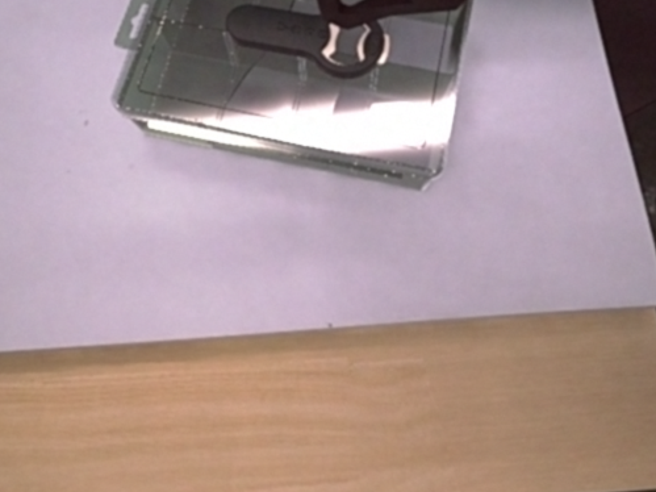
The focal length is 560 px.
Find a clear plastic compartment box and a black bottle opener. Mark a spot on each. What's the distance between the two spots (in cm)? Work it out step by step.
Clear plastic compartment box: at (408, 145), depth ~ 32.0 cm
Black bottle opener: at (304, 28), depth ~ 33.3 cm
Difference across the image ~ 9.2 cm
Depth difference = 33.3 - 32.0 = 1.3 cm
Straight-line distance = sqrt(difference across the image**2 + depth difference**2) = sqrt(9.2**2 + 1.3**2) = 9.3 cm
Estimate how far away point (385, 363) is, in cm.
34.6
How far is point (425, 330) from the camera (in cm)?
35.3
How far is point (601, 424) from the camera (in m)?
0.336
